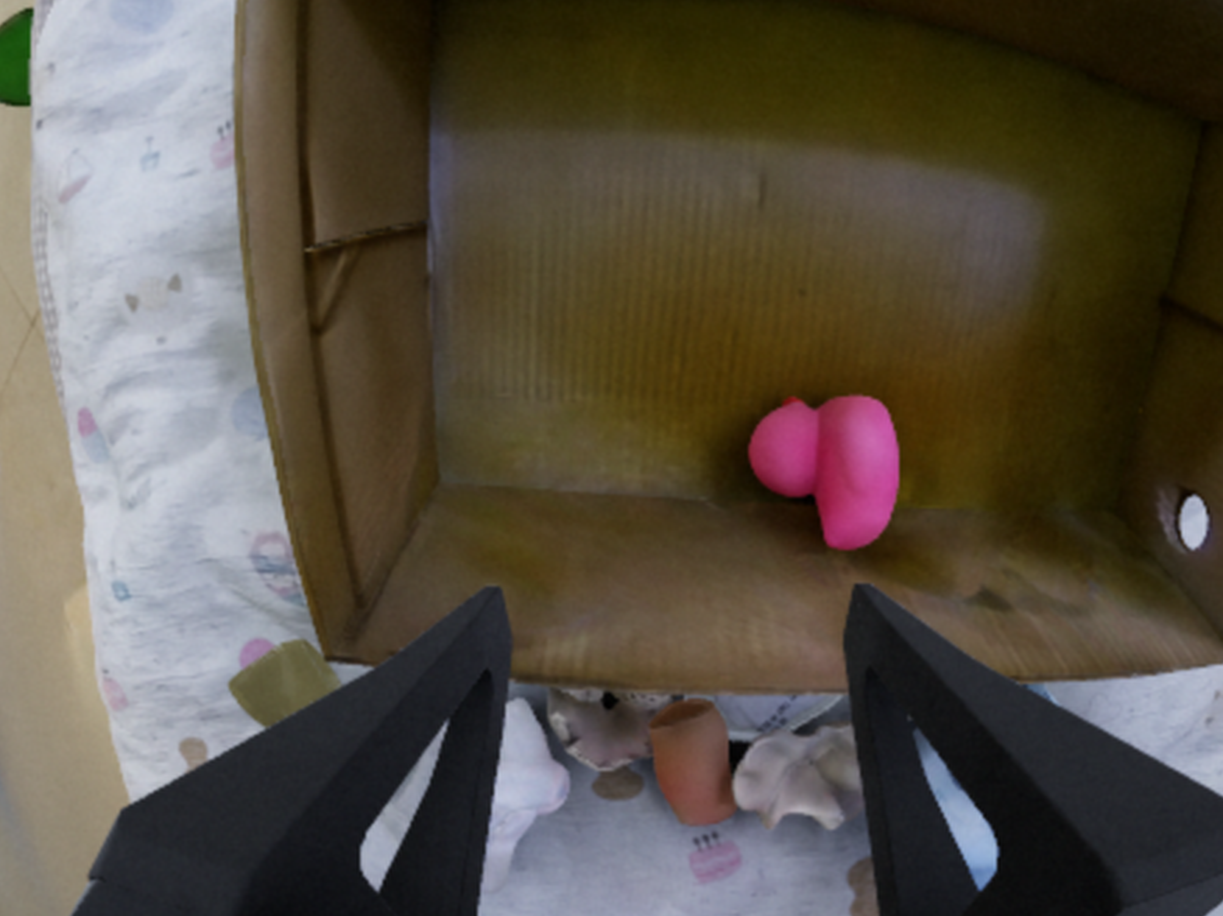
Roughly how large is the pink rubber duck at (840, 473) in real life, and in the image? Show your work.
Physical span ≈ 4.5 cm
Edges: (754, 473), (899, 473)
Apparent span = 899 - 754 = 145 px
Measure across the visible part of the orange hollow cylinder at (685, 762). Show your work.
Physical span ≈ 2.6 cm
Edges: (654, 767), (728, 757)
Apparent span = √((728 - 654)² + (767 - 757)²) = 75 px
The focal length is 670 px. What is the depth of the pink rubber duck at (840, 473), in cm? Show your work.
Distance = focal length × physical span / apparent span = 670 × 4.5 / 145 = 20.8 cm
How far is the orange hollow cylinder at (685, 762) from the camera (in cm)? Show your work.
Distance = focal length × physical span / apparent span = 670 × 2.6 / 75 = 23.2 cm
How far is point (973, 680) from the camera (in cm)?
7.2
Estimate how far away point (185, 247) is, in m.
0.205
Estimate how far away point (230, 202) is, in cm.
20.6
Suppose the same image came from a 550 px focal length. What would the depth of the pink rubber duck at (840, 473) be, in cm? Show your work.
Distance = focal length × physical span / apparent span = 550 × 4.5 / 145 = 17.1 cm
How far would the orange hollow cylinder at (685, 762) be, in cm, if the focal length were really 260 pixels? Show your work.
Distance = focal length × physical span / apparent span = 260 × 2.6 / 75 = 9.0 cm
